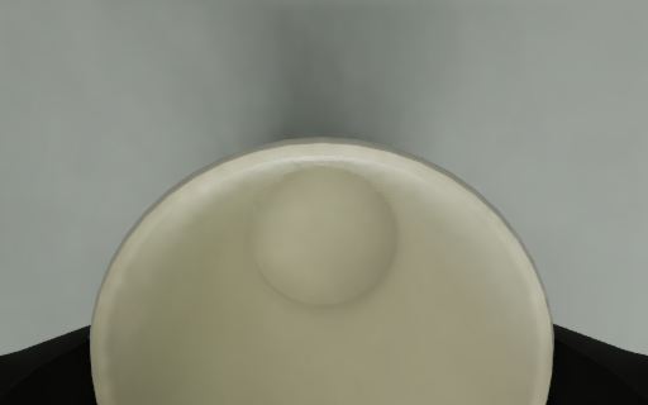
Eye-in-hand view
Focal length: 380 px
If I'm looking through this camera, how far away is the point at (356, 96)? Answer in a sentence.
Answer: Relative to the camera, the point at (356, 96) sits at a depth of 0.135 m.
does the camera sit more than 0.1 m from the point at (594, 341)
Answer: No
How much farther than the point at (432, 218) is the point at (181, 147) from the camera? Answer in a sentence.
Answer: The additional distance from the camera to the point at (181, 147), beyond the point at (432, 218), is 0.052 m.
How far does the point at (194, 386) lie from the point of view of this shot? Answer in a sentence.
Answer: The camera sees the point at (194, 386) at a depth of 0.081 m.
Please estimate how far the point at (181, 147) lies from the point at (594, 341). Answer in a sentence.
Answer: The actual distance between the point at (181, 147) and the point at (594, 341) is close to 0.131 m.
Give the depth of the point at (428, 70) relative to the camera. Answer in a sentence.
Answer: Looking through the camera, the point at (428, 70) is about 0.133 m away.
